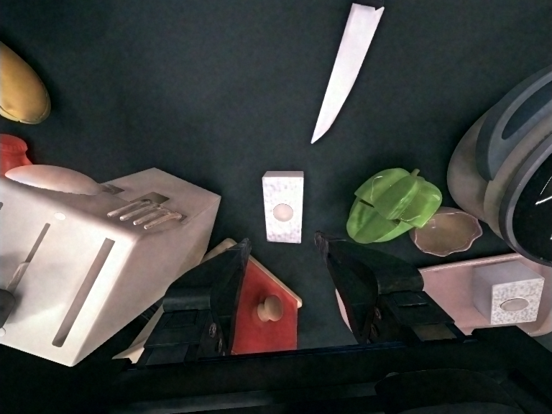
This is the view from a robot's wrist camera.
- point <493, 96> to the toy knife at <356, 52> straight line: 10 centimetres
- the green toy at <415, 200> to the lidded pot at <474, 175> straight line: 4 centimetres
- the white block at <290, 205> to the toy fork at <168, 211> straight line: 9 centimetres
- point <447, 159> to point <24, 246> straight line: 27 centimetres
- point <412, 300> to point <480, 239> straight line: 18 centimetres
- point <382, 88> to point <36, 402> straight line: 50 centimetres
